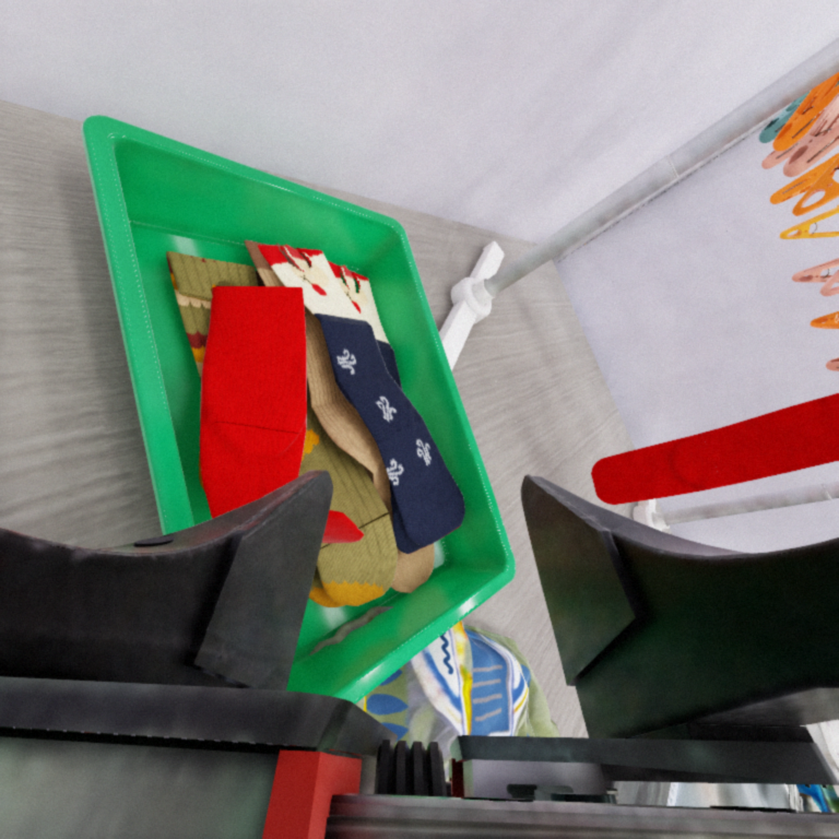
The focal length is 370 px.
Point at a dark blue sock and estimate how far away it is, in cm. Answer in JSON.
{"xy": [388, 411], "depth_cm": 31.1}
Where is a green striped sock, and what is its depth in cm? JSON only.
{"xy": [195, 300], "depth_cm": 26.3}
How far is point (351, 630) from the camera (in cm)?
26.9
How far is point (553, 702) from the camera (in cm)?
39.9
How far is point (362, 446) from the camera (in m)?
0.28
